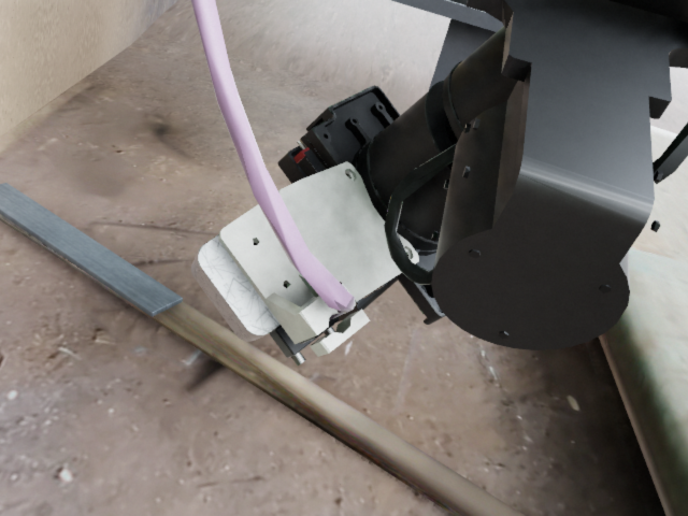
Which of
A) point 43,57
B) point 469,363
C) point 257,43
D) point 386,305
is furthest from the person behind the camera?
point 257,43

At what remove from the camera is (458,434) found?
0.406 meters

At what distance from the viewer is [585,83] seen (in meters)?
0.229

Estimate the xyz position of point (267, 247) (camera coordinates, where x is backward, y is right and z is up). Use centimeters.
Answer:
(-29.5, -2.9, 0.4)

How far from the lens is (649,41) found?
0.249 meters

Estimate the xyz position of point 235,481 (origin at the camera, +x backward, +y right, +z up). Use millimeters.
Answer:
(-339, -47, -97)

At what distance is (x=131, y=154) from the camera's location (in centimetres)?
58.4

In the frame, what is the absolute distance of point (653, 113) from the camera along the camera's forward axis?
0.235m

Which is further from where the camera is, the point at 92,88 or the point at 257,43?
the point at 257,43

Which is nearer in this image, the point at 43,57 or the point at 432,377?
the point at 432,377

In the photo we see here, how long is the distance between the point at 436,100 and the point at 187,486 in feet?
0.625

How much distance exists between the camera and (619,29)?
251 mm

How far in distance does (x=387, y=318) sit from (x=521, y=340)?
0.235 m

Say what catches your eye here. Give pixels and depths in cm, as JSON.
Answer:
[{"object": "long thin brown bar", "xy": [176, 317], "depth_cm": 42.2}, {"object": "grey metal strip", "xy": [67, 235], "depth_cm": 45.5}]

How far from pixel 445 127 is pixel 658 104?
92 mm

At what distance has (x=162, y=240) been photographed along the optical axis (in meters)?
0.492

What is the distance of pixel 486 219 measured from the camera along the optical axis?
0.719 ft

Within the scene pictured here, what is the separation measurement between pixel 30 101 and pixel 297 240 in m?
0.433
